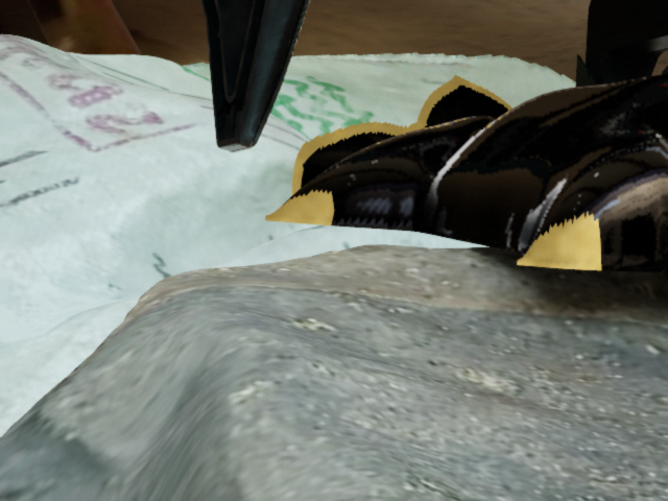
pixel (99,90) camera depth (cm) = 106.9
pixel (109,187)-pixel (591,288) closer to camera = pixel (591,288)
the shiny black ornament @ (583,201) depth value (cm) = 42.3
pixel (605,473) depth (cm) = 38.5
